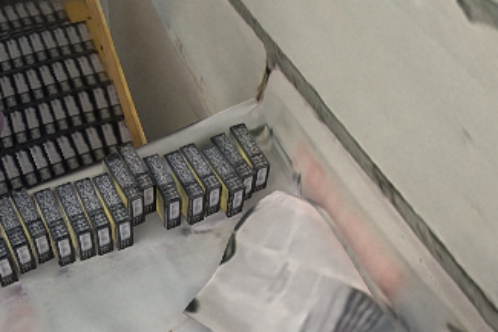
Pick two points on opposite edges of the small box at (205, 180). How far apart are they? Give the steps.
Physical size ~ 7.9 cm
Edge pixels: (191, 144), (217, 211)
Size in the image = sqrt((217 - 191)**2 + (211 - 144)**2) = 72 px
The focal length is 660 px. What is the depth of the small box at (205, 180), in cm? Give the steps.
Distance = focal length * physical size / size in the image = 660 * 7.9 / 72 = 72.4 cm
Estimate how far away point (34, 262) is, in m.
0.674
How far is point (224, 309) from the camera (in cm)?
63.9
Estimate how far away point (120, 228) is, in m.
0.669
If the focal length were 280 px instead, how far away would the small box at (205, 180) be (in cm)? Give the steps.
Distance = focal length * physical size / size in the image = 280 * 7.9 / 72 = 30.7 cm
